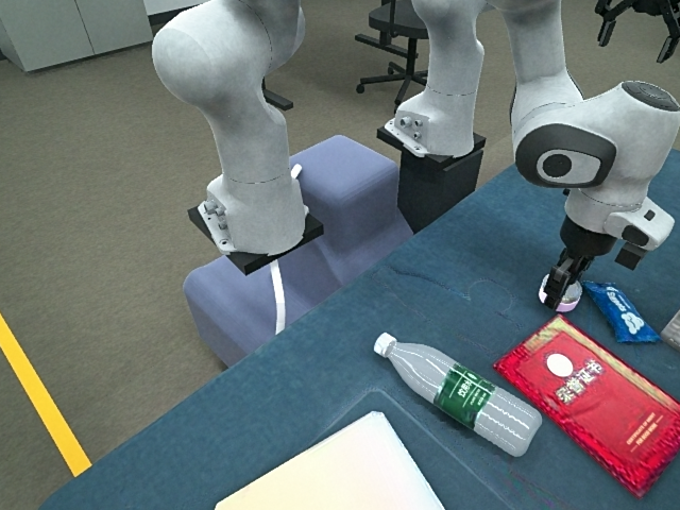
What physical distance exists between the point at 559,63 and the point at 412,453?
1.736 ft

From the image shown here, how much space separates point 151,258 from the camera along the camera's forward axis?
1880 millimetres

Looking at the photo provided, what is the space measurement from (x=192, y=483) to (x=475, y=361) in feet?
1.32

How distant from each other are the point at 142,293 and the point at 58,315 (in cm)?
27.6

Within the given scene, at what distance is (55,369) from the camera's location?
1513mm

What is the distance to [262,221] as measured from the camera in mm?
779

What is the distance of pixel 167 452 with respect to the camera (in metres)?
0.58

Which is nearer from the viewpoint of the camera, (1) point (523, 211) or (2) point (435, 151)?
(1) point (523, 211)

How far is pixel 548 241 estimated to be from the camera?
0.86 meters

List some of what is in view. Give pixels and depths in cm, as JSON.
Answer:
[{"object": "blue snack packet", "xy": [630, 322], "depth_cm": 69.3}, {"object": "clear water bottle", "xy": [494, 405], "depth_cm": 54.8}, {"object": "red certificate booklet", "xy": [626, 413], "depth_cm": 59.3}]

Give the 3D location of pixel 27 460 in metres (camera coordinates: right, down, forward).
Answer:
(-0.843, 0.556, 1.301)

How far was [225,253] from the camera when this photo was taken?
0.82m

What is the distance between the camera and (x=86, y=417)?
139.0cm

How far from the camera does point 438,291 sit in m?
0.77

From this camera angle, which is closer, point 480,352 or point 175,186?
point 480,352

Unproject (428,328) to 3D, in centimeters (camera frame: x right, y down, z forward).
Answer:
(13.8, 11.4, 71.2)

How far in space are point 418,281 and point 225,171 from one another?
0.36m

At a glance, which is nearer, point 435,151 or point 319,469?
point 319,469
